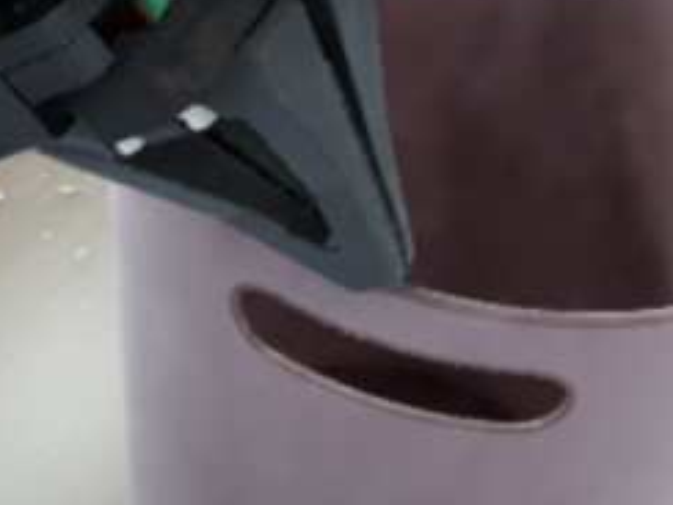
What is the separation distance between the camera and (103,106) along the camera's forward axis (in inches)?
9.88

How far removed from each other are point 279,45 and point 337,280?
73mm

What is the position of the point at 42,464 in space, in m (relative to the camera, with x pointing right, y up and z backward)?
(-0.120, -0.087, -0.636)

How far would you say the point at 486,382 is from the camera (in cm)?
66.0

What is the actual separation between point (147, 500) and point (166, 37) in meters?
0.274

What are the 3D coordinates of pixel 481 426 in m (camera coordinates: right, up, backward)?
(0.035, -0.041, -0.362)

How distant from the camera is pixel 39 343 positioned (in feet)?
2.219

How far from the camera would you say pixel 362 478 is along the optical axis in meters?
0.390

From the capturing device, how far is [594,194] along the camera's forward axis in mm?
567

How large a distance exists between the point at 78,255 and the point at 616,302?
0.260 m

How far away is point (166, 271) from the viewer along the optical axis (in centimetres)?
38.4

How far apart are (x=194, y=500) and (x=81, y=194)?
31.3 centimetres

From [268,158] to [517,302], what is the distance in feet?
1.036

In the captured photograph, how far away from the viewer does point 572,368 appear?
342mm

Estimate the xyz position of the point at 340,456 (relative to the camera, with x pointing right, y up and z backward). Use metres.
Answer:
(0.001, -0.051, -0.385)

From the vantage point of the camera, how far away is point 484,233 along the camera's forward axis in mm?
608

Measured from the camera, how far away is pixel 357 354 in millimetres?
666
